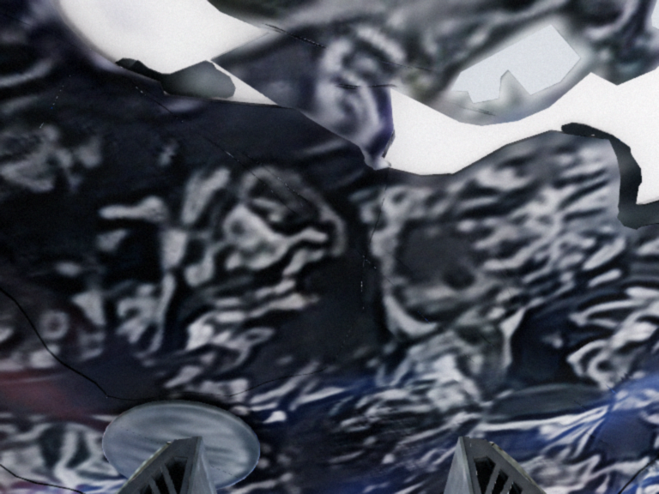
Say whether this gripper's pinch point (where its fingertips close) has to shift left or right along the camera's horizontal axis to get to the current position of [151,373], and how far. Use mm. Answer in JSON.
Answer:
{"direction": "left", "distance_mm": 35}

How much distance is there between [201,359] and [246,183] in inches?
1.69

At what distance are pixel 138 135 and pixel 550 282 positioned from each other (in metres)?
0.092

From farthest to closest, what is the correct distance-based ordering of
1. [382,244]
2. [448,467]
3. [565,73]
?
1. [448,467]
2. [382,244]
3. [565,73]

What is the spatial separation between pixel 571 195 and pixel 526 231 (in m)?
0.011

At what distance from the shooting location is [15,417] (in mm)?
144

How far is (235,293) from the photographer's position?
0.394ft

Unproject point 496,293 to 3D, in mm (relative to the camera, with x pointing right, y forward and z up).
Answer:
(37, 129, -10)

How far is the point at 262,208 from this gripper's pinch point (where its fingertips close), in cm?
5.0

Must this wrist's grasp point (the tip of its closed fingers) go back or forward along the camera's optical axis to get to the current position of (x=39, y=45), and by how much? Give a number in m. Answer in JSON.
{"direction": "back", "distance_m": 0.018}

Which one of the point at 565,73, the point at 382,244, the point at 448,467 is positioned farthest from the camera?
the point at 448,467

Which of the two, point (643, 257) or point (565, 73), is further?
point (643, 257)

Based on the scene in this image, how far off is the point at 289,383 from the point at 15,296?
6.1cm

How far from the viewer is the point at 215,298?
0.393ft

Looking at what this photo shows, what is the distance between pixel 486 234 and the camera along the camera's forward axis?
12.4 centimetres

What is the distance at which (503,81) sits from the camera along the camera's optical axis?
0.344ft

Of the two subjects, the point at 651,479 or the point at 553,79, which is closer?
the point at 553,79

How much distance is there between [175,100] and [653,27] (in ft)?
0.272

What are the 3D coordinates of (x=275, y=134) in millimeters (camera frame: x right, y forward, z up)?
(-10, 111, 21)

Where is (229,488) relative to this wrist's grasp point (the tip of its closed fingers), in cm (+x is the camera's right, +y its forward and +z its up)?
(-2.3, 5.3, -2.7)

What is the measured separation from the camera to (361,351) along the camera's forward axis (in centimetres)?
13.3

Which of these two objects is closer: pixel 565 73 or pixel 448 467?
pixel 565 73

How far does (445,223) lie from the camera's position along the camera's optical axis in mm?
123

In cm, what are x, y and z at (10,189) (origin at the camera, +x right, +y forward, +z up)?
(-5.6, 10.4, 1.0)

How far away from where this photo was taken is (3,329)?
0.121 m

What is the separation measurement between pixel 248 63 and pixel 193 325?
0.055 meters

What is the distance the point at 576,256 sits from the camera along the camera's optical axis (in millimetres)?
129
